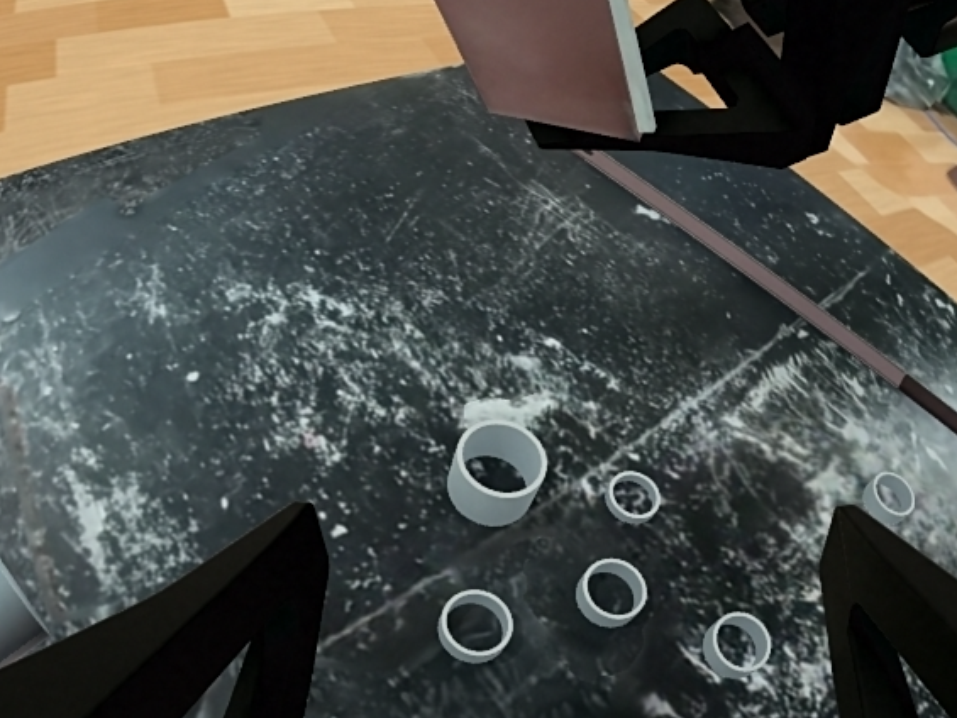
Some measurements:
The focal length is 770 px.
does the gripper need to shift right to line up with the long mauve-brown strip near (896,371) yes
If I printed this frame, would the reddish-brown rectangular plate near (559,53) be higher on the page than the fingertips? yes
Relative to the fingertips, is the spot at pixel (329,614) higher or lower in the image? lower
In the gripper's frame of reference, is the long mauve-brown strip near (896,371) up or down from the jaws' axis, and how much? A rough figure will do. down 10 cm
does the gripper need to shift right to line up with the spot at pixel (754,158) yes
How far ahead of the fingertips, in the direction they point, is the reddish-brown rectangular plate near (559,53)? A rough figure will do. ~11 cm
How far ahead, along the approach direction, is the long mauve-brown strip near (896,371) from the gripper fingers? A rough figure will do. ~20 cm
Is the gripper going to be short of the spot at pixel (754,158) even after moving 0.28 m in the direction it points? no
